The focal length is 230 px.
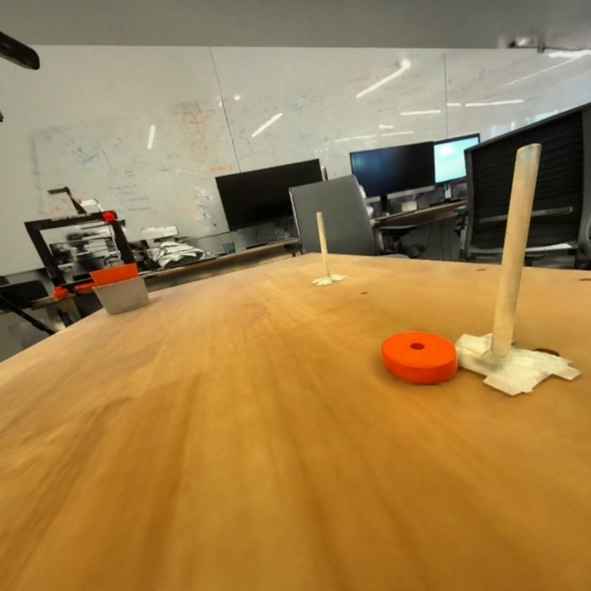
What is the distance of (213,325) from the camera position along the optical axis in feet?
0.878

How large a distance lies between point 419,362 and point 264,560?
9.5cm

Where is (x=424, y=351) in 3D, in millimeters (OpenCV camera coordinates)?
(68, 30, 122)

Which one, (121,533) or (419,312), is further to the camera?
(419,312)

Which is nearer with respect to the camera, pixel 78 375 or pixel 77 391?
pixel 77 391

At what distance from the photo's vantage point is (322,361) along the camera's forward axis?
0.151m

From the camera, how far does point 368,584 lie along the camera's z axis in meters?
0.056

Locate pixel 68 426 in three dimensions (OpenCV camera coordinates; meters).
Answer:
(-0.139, 0.080, 0.140)

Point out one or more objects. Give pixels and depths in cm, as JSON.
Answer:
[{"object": "grey measuring cup", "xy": [112, 301], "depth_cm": 43.6}, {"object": "orange ring", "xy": [424, 365], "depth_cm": 11.1}, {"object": "orange cup", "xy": [121, 275], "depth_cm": 44.0}, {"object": "peg stand", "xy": [489, 349], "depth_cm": 11.6}]

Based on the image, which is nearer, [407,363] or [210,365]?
[407,363]

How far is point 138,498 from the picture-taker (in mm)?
88

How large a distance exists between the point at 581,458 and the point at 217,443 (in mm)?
131

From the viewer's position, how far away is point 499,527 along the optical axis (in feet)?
0.199

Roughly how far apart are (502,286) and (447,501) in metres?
0.093

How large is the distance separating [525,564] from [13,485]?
0.635 ft

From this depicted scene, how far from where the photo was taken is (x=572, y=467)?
0.070 meters

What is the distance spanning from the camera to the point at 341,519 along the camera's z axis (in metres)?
0.069

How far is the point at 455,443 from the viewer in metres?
0.083
